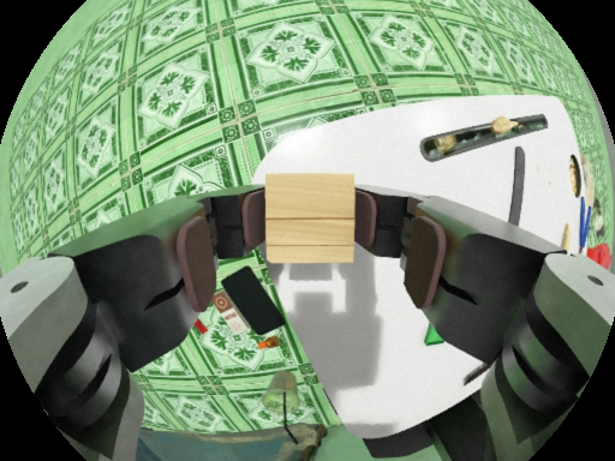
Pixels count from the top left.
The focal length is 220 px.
Operator: How far off is the black phone @ [249, 288] from whoever took this picture? Answer in a sentence.
Robot: In this image, the depth of the black phone @ [249, 288] is roughly 24 inches.
Operator: From where this photo was taken, how far away is the pale rectangular wood block @ [316, 221]? Answer in a sentence.
Robot: The pale rectangular wood block @ [316, 221] has a depth from the camera of 5 inches.
Operator: I want to know how far the dark grey flat strip @ [520, 172] is from the camera. Answer in a sentence.
Robot: The dark grey flat strip @ [520, 172] has a depth from the camera of 9 inches.
